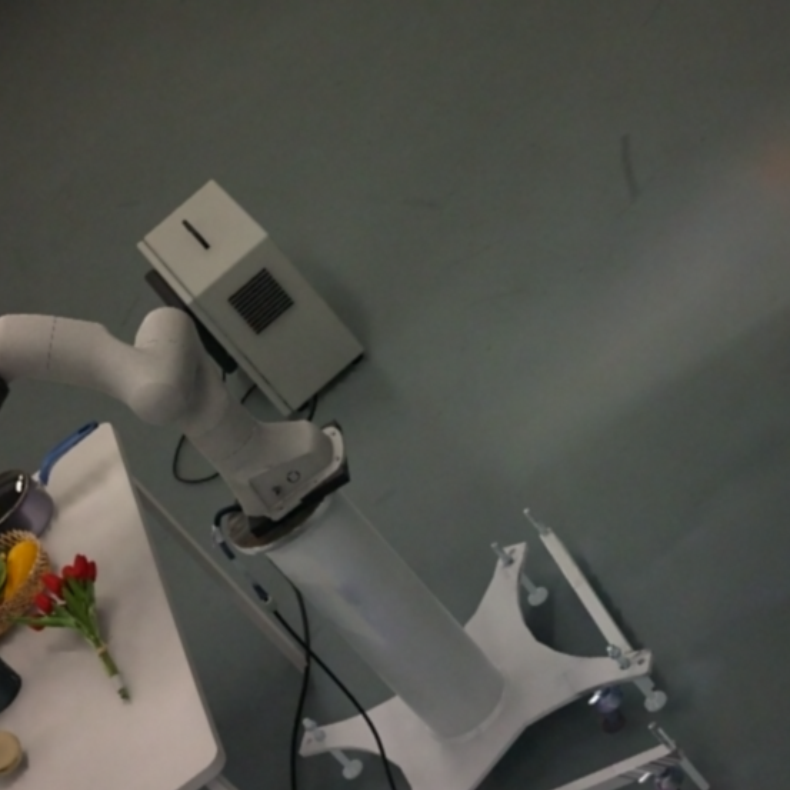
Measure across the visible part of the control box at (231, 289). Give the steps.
Physical span ≈ 60.7 cm
Opposite edges: (169, 215), (317, 392)
Apparent span = sqrt((317 - 169)^2 + (392 - 215)^2) = 231 px
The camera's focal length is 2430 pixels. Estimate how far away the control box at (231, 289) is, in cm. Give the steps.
Depth = focal length * physical span / apparent span = 2430 * 60.7 / 231 = 638.5 cm
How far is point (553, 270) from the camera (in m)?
5.856
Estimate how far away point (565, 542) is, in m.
5.101
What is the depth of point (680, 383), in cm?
525.4
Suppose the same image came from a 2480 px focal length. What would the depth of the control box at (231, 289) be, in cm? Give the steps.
Depth = focal length * physical span / apparent span = 2480 * 60.7 / 231 = 651.7 cm
